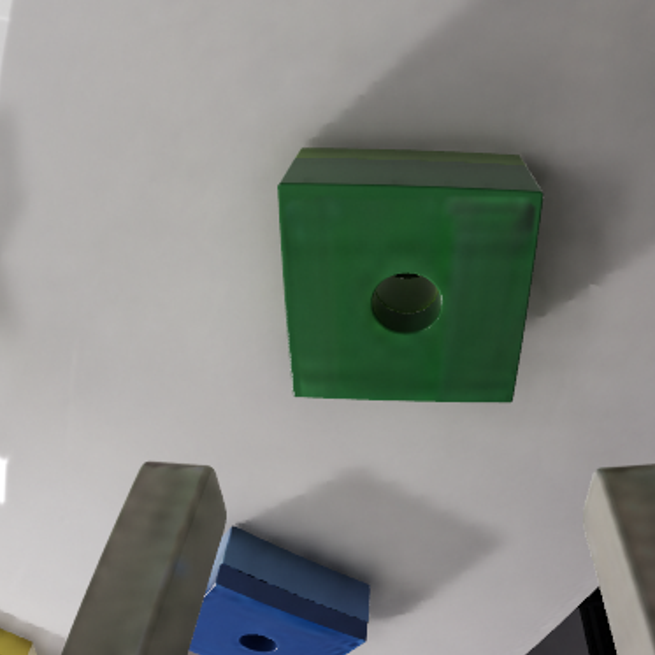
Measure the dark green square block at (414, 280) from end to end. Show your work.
True size ≈ 5.9 cm
Edge pixels: (282, 277), (532, 284)
Size in pixels = √((532 − 282)² + (284 − 277)²) = 250 px
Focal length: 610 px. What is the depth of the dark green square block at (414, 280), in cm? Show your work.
Depth = focal length × true size / size in pixels = 610 × 5.9 / 250 = 14.4 cm
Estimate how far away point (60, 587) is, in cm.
26.7
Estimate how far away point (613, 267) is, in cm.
17.5
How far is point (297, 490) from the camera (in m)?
0.22
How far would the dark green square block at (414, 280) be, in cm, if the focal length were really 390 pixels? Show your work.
Depth = focal length × true size / size in pixels = 390 × 5.9 / 250 = 9.2 cm
